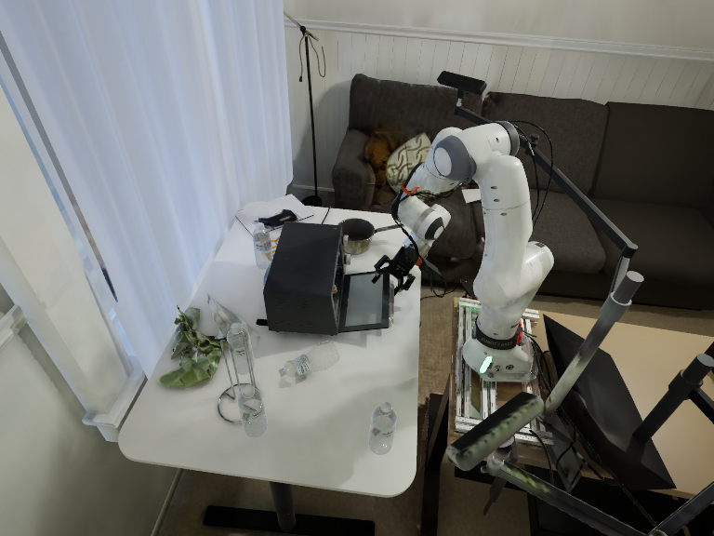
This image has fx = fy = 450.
Q1. Check whether the distance from the camera to the green leafy bag near (196, 369) is below 1 meter.
Options: Yes | No
A1. No

Q2. Quick one: the water bottle near (252, 422) or the black toaster oven near (310, 262), which is farther out from the camera?
Options: the black toaster oven | the water bottle
A2. the black toaster oven

Q3. Can you see whether the spot at pixel (564, 383) or the empty bottle near (322, 361) is farther from the camera?
Options: the empty bottle near (322, 361) | the spot at pixel (564, 383)
A3. the empty bottle near (322, 361)

Q4. Can you see whether the spot at pixel (319, 275) or the spot at pixel (489, 177) is farther from the camera?
Options: the spot at pixel (489, 177) | the spot at pixel (319, 275)
A4. the spot at pixel (319, 275)

Q5. depth of the spot at pixel (172, 347)
Options: 1.41 meters | 0.70 meters
A5. 1.41 meters

